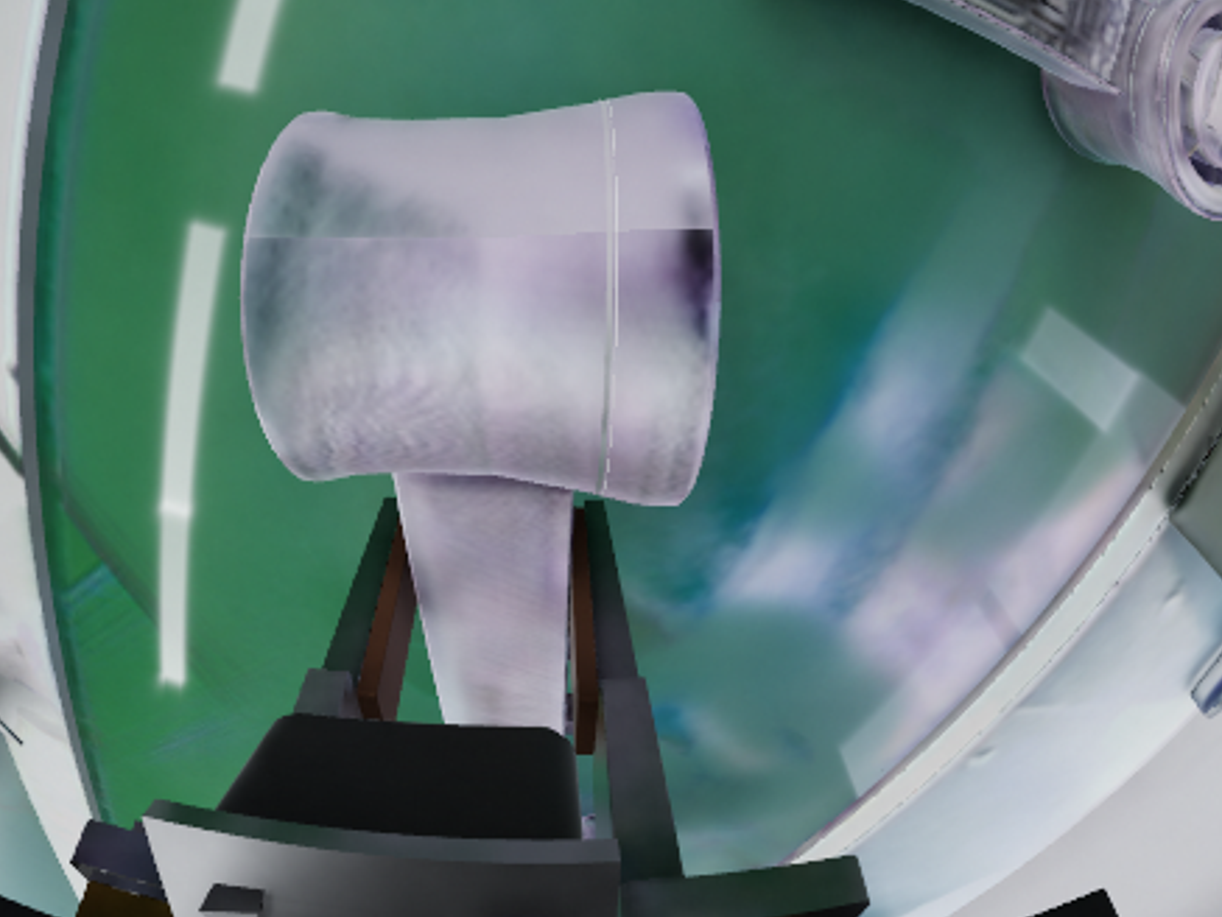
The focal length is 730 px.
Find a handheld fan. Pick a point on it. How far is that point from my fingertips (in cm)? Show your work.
Where the fingertips would meet: pixel (494, 534), depth ≈ 13.9 cm
Handheld fan: pixel (468, 294), depth ≈ 7.9 cm
Ahead = object depth − fingertip depth = 7.9 − 13.9 = -6.0 cm
Right of the fingertips ≈ 0.1 cm
Down from the fingertips ≈ -4.1 cm
Distance = √(ahead² + right² + down²) = √((-6.0)² + 0.1² + (-4.1)²) = 7.3 cm
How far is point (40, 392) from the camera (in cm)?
18.6
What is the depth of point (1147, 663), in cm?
29.9
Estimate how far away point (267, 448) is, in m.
0.20
